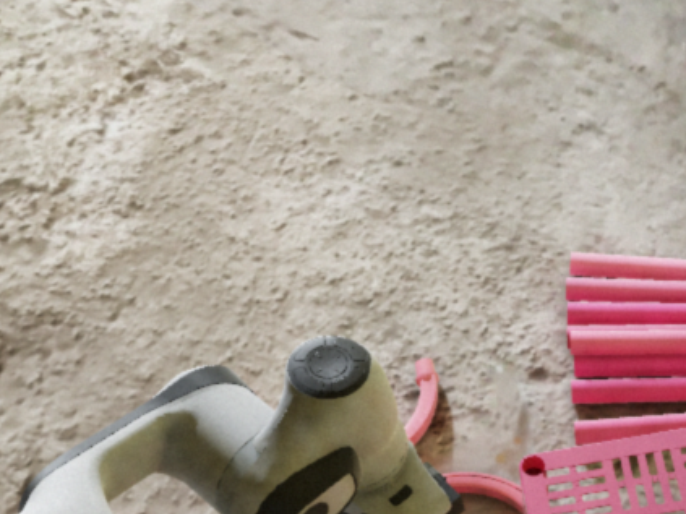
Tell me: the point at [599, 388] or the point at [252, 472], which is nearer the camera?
The point at [252, 472], it seems.

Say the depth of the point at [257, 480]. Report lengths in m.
That's 2.46 m.

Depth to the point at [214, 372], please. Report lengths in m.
Approximately 2.54 m.

